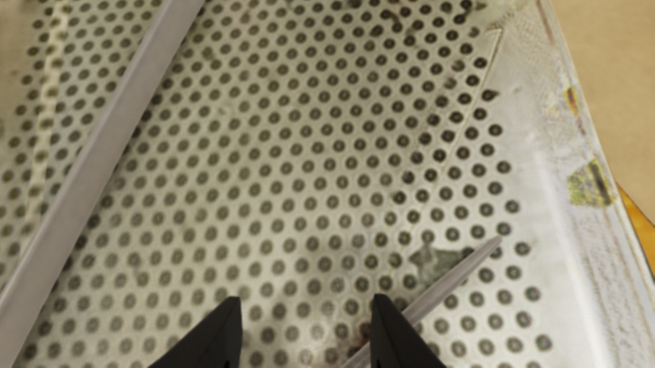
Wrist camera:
Operator: how far sideways is the perforated metal tray at (37, 185) from the tool tip
(Unit: inches)
Robot: 5.3 inches to the left
Operator: how far to the surface at (454, 5) from gripper tips in each direction
(Unit: inches)
Robot: 2.6 inches to the right; 2.2 inches up; 6.5 inches forward
Operator: How far away from the fingertips is the surface at (104, 98)? (Unit: inches)
Robot: 6.8 inches
Operator: Let me know the depth of the perforated metal tray at (37, 185). (Unit: inches)
Robot: 8.6 inches
Operator: Relative to where the hand is now, is the surface at (173, 107) left or right?
Robot: Left
Operator: How far ahead of your fingertips is the surface at (173, 107), counting only the way the gripper faces? (Unit: inches)
Robot: 5.2 inches
